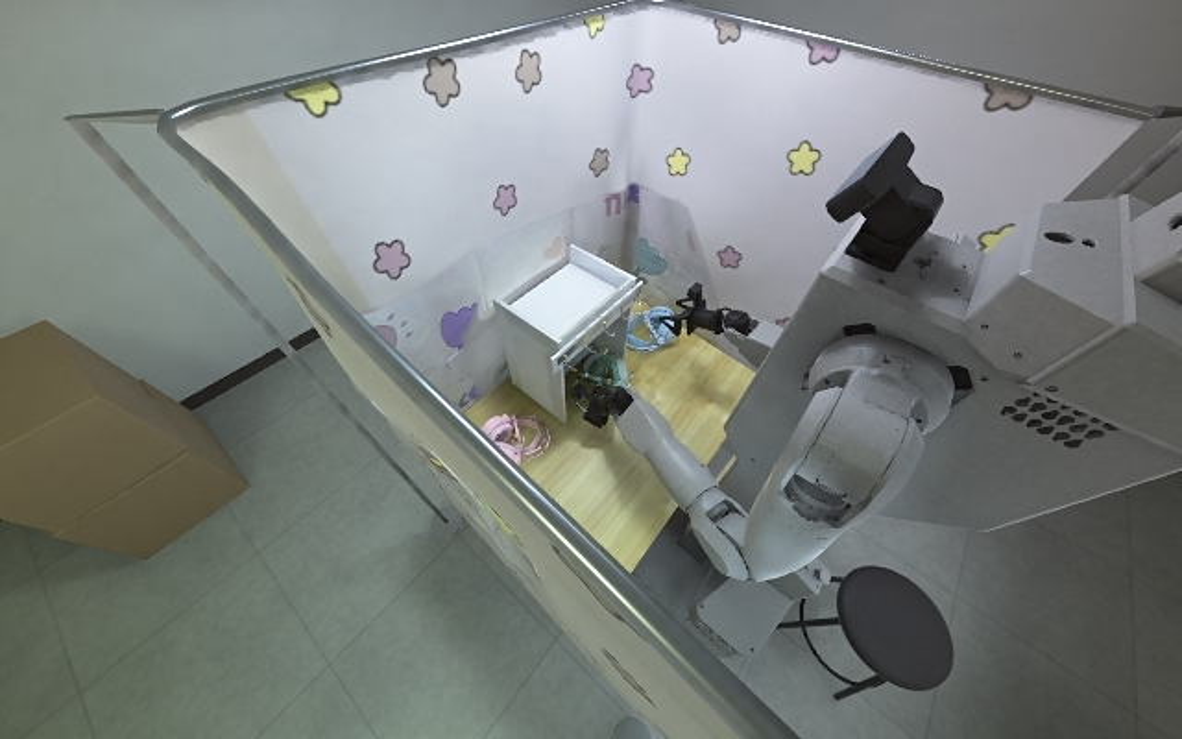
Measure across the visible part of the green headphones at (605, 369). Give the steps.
Physical size ~ 15.2 cm
Endpoints: (583, 365), (627, 374)
Size in pixels = sqrt((627 - 583)**2 + (374 - 365)**2) = 45 px
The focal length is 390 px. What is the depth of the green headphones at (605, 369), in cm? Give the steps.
Distance = focal length * physical size / size in pixels = 390 * 15.2 / 45 = 131.7 cm
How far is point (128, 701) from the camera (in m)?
1.370
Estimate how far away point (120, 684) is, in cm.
139.7
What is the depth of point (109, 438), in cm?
133.4
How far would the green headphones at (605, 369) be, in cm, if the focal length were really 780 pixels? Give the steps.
Distance = focal length * physical size / size in pixels = 780 * 15.2 / 45 = 263.5 cm
